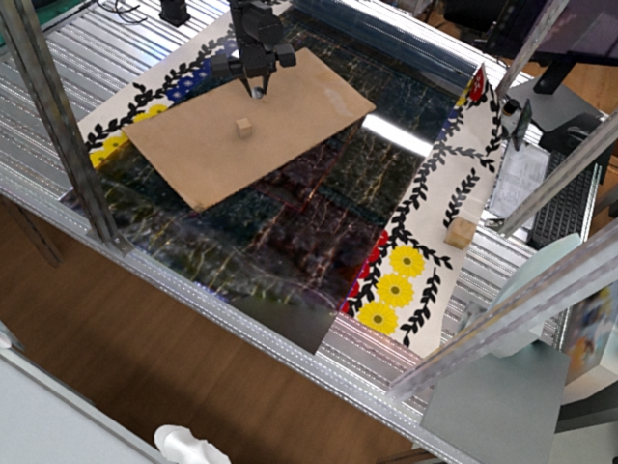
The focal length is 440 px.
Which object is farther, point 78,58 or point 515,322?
point 78,58

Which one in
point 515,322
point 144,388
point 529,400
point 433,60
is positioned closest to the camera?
point 515,322

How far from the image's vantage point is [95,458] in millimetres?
142

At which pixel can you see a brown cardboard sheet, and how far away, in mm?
(197,171), 1000 mm

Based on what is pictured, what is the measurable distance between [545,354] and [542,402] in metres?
0.10

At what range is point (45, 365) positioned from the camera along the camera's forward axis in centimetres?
145.1

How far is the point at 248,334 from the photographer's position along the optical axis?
33.09 inches

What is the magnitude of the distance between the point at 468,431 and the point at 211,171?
74.7cm

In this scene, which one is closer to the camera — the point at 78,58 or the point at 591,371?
the point at 591,371

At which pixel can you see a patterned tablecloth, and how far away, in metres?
(389, 302), 0.911 metres

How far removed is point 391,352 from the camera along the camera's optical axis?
864 mm

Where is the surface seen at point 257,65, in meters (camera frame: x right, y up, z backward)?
(-0.105, 0.342, -0.911)

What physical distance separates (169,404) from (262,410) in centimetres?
29.6

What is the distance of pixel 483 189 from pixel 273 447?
1.02m

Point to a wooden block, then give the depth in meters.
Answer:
[465, 230], 0.974 meters

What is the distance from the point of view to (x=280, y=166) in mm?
1053

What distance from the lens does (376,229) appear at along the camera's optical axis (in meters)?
1.00

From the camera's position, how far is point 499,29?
107.4 centimetres

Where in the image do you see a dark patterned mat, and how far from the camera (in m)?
(240,241), 0.934 m

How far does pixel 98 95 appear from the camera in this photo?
3.567 feet

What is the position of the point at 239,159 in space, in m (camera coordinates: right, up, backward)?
(-0.160, 0.168, -1.038)
